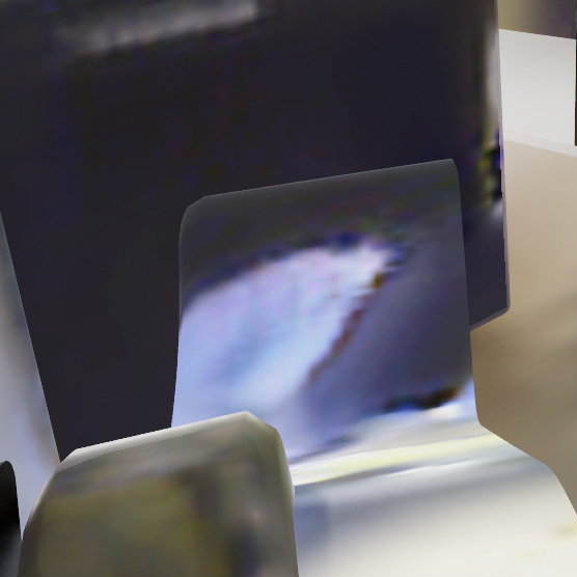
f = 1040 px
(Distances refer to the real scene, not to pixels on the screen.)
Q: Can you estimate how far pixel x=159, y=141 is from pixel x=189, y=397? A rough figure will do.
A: Around 9 cm
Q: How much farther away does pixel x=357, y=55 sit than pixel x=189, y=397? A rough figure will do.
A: Around 8 cm
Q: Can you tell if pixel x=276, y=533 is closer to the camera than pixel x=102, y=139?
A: Yes
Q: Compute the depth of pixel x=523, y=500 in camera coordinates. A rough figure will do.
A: Around 16 cm
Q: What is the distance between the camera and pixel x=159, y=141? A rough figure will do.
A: Around 30 cm
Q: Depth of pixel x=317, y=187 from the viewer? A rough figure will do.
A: Around 29 cm
